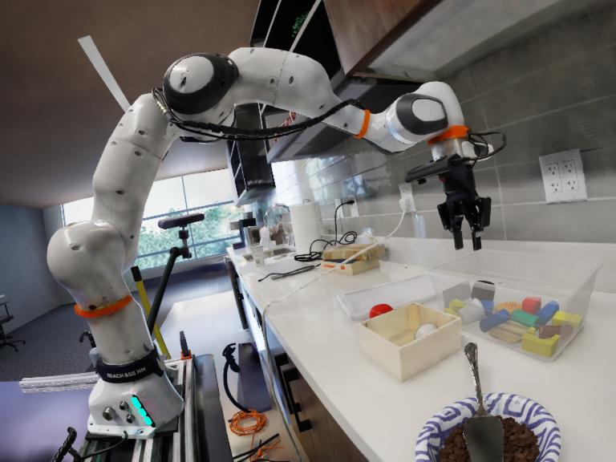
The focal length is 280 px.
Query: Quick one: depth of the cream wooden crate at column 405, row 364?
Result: About 363 mm.
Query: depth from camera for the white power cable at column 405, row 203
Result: About 1002 mm.
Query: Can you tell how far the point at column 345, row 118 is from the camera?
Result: About 545 mm.
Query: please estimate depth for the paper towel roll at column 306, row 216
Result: About 1815 mm.
